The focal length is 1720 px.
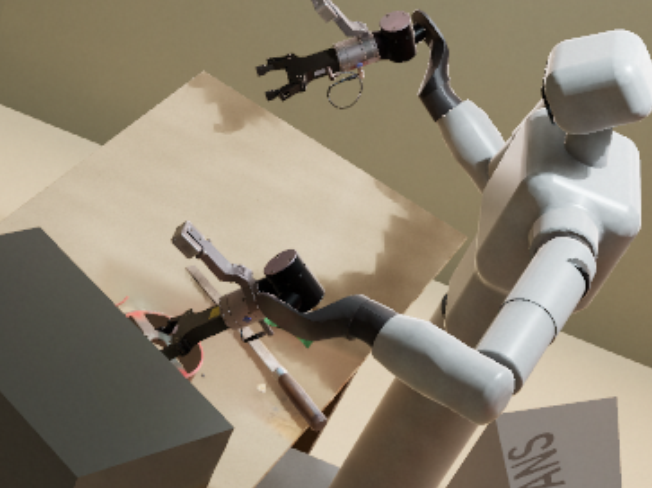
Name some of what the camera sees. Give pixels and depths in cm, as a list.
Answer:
- large dark grey box (58, 409): 208.6 cm

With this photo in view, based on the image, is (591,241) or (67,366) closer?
(67,366)

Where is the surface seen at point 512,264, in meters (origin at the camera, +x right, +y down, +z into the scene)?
(0.289, 0.033, 2.723)

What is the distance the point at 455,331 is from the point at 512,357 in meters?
0.482

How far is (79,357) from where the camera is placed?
2.172m

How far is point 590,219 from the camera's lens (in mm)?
2646

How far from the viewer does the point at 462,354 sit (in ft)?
7.792

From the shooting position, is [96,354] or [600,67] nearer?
[96,354]

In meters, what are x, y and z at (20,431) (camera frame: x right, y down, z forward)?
(-0.370, 0.228, 2.065)

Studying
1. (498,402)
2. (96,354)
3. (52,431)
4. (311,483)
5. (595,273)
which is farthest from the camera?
(311,483)

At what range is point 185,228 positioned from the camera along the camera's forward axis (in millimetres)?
2506

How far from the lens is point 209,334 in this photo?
8.459 ft

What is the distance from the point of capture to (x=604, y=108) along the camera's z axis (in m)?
2.605

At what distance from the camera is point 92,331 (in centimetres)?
222.0

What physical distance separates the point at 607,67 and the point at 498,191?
30.7 centimetres

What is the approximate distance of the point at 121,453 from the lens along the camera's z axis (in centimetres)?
207.3

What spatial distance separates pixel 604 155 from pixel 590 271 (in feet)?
0.755

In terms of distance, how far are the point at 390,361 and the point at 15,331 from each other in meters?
0.546
